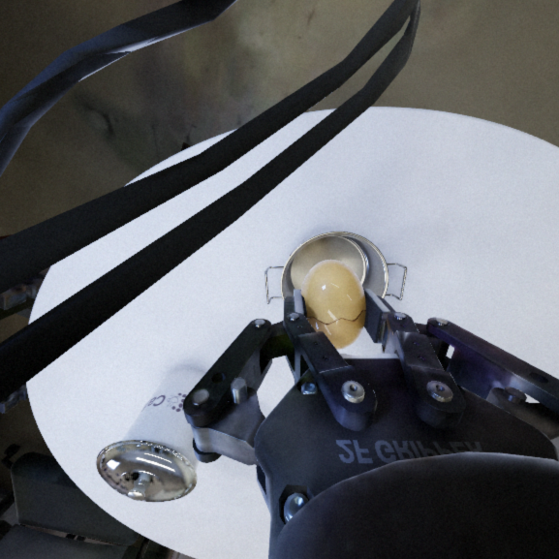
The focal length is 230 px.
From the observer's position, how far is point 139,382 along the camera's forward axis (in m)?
0.30

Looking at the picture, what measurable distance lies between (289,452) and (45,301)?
34.4 cm

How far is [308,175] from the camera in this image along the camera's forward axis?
0.682 ft

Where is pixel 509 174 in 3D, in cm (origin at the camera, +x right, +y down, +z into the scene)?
(20.4, -9.2, 20.1)

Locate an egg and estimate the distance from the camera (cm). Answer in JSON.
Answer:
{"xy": [342, 287], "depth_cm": 13.4}

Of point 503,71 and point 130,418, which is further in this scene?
point 503,71

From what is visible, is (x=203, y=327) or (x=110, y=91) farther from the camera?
(x=110, y=91)

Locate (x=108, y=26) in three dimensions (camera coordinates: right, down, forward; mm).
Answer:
(-538, -797, 758)

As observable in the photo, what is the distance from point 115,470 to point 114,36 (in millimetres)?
291

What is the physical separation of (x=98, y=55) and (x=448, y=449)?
0.463 feet

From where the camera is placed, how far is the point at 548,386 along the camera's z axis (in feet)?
0.24

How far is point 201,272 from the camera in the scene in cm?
24.5

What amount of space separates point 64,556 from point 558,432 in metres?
1.63

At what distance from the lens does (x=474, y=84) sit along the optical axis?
30.12 inches

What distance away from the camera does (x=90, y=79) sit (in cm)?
80.8

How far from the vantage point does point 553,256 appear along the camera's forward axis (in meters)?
0.22

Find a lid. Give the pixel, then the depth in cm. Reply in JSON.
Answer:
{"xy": [161, 479], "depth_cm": 20.0}

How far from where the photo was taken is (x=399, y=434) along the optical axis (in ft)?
0.20
